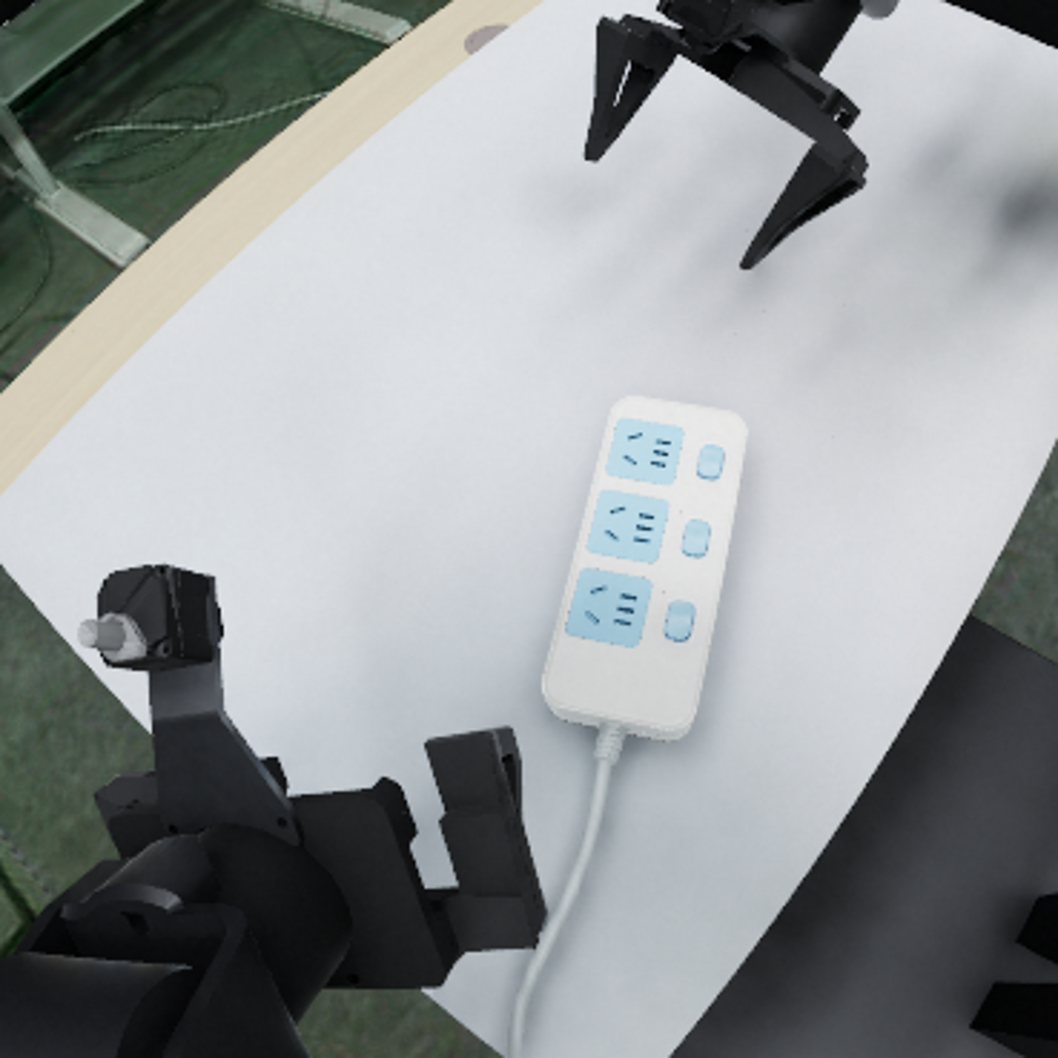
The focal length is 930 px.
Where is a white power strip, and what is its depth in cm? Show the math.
Position in the image: (660, 448)
Endpoints: (570, 566), (719, 596)
Span in pixels = sqrt((719 - 570)^2 + (596 - 566)^2) = 152 px
Actual span: about 7.0 cm
Depth = focal length * actual span / span in pixels = 930 * 7.0 / 152 = 42.8 cm
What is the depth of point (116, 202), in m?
1.753
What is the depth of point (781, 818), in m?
0.391
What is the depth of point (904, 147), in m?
0.566
